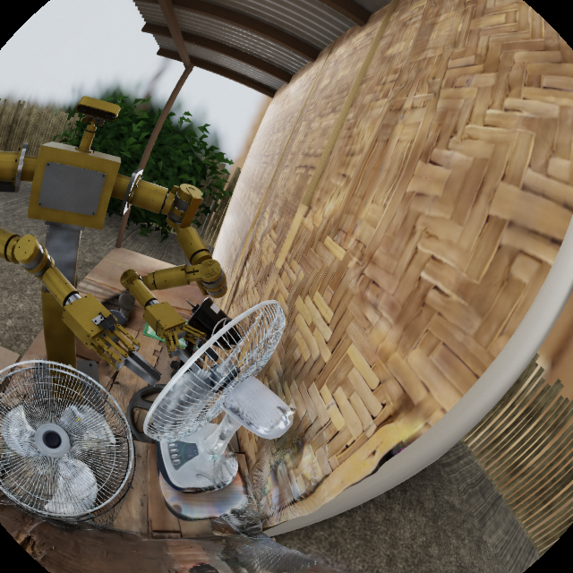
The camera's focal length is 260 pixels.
Question: What's the camera depth reading for the spot at pixel [248, 387] (centimeters)?
Answer: 55.1 cm

Question: What's the camera depth reading for the spot at pixel [162, 531] (centimeters)?
Answer: 42.6 cm

Question: What's the camera depth reading for the white desk fan at [203, 446] (centimeters)?
Answer: 68.5 cm

Question: What's the camera depth reading for the spot at pixel [107, 455] (centimeters)?
Answer: 53.9 cm

Question: What's the camera depth reading for the spot at pixel [231, 495] (centimeters)?
Answer: 64.0 cm

Question: What's the camera depth reading for the spot at pixel [137, 513] (centimeters)?
Answer: 43.8 cm

Question: How far from the spot at pixel [162, 531] is the white desk fan at [203, 446] (centimeters)?
Answer: 32.8 cm

Question: Given the spot at pixel [39, 264] and the spot at pixel [235, 437], return the one farther from the camera.
Answer: the spot at pixel [235, 437]

